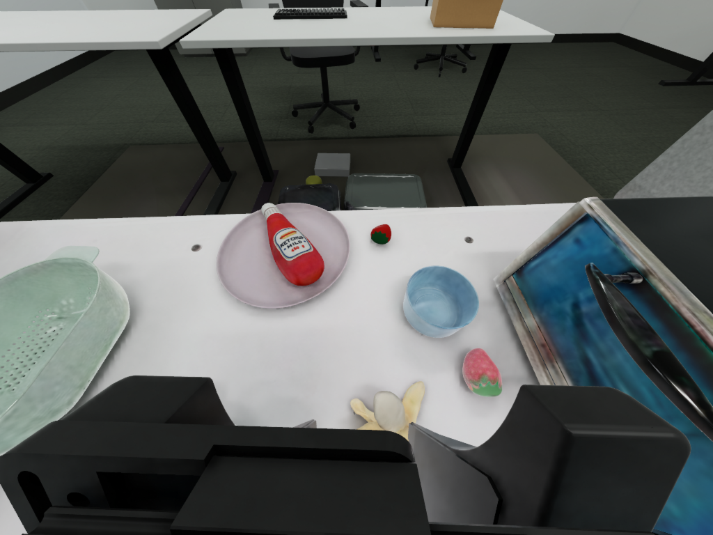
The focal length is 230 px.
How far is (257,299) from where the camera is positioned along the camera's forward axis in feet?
1.37

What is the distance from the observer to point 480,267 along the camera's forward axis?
462 millimetres

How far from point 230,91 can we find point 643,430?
1.53 metres

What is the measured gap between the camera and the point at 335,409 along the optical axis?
0.33 meters

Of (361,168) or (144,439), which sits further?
(361,168)

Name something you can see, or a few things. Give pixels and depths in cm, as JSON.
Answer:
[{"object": "blue bowl", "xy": [455, 306], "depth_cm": 41.0}, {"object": "black keyboard", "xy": [330, 14], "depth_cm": 110.6}, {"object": "pink strawberry", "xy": [476, 375], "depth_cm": 31.2}]

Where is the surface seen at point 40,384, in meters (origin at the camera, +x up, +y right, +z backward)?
(-0.137, -0.369, -0.264)

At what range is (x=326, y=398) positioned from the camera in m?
0.33

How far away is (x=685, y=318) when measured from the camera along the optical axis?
193 millimetres

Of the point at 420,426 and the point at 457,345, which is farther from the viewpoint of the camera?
the point at 457,345

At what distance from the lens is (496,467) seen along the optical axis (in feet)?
0.18

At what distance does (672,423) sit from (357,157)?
184.1cm

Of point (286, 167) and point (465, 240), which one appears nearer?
point (465, 240)

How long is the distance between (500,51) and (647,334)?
151.4 centimetres

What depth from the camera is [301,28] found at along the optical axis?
1.00 m

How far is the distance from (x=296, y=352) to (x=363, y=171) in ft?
4.99

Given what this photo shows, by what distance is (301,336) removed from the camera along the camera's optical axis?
0.38 metres

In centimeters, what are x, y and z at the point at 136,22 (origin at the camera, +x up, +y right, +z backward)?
(116.0, -104.4, -107.1)
